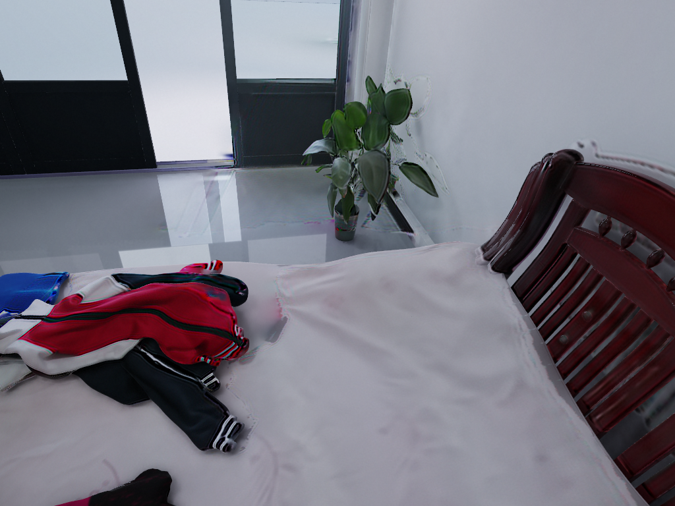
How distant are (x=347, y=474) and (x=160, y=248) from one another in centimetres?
169.2

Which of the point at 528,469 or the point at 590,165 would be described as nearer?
the point at 528,469

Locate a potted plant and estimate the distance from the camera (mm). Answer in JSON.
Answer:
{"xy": [343, 179], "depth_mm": 1834}

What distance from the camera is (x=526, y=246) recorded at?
1.289 meters

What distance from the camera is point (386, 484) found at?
83.9 centimetres

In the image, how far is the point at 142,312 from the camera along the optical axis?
1.007 meters

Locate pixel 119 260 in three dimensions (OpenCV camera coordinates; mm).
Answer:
(-1062, 37, 2096)

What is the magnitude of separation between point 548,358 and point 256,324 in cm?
76.6

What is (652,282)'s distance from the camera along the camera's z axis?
3.072 ft

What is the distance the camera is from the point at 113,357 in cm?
96.0

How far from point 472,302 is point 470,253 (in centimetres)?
20.0

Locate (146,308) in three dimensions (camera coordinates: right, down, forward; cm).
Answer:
(-44.9, 13.0, 101.3)

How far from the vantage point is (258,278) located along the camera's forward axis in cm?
128.0

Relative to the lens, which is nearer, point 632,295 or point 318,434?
point 318,434

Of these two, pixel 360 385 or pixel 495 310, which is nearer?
pixel 360 385

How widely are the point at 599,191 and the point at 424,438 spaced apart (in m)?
0.725

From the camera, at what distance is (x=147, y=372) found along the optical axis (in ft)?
3.068

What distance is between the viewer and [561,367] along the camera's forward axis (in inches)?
43.72
